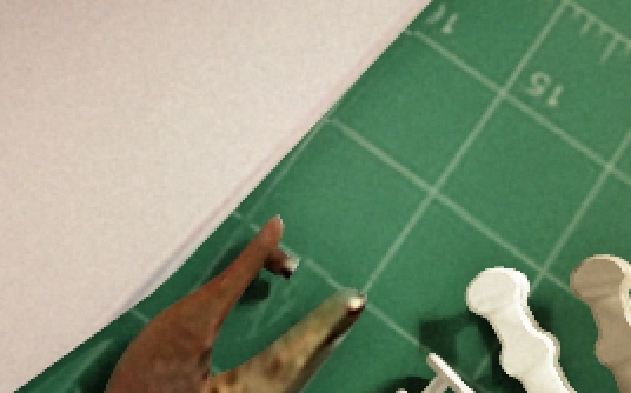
(1) Estimate the camera's range to the spot at 267,22. Report lengths in meters. Just the number.
Solution: 0.200
(2) If I'm looking through this camera, how far away is the spot at 198,172? Report lengths in meters. Just the number.
Solution: 0.191
(3) So how far away from us is the spot at 90,274 in this picture? Report lengths in meters. Just the number.
Solution: 0.184
(4) Quick check: how far is the spot at 90,274 from the spot at 198,172? Report lengths in meters. Just the number.
Solution: 0.026
(5) What's the camera's distance to the spot at 27,34? Report lengths in meters. Just the number.
Solution: 0.197
